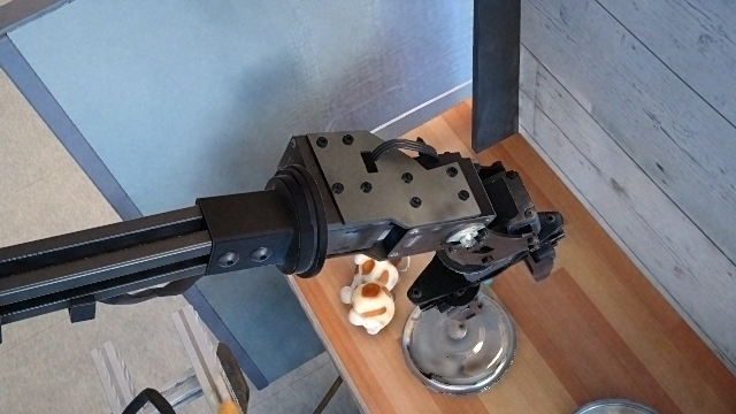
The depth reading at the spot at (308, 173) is 31.6 cm.
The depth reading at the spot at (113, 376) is 66.0 cm.
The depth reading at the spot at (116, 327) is 128.0 cm.
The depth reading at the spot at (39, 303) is 27.7 cm.
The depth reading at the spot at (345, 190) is 32.3 cm.
